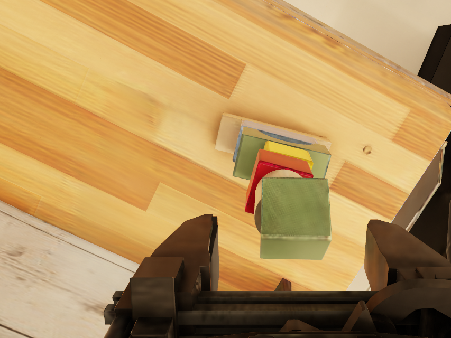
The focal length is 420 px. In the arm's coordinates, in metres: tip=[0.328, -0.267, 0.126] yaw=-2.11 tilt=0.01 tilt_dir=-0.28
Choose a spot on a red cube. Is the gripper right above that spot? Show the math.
Red cube: pixel (266, 160)
Spot straight below the gripper: (286, 213)
Offset right in the picture ≈ -0.009 m
Offset up in the picture ≈ 0.011 m
Picture right, in the arm's axes = (cos(yaw), sin(yaw)) = (cos(-2.11), sin(-2.11)) = (-0.513, -0.858)
Picture up, in the arm's axes = (-sin(yaw), cos(yaw)) = (0.858, -0.513)
Move = offset right × picture right + offset up × picture up = -0.009 × (-0.513, -0.858) + 0.011 × (0.858, -0.513) = (0.014, 0.002) m
Target = tip + move = (0.328, -0.267) + (0.014, 0.002) = (0.342, -0.265) m
Length of the move = √(0.014² + 0.002²) = 0.014 m
Lined up (within 0.02 m)? 0.014 < 0.02, so yes
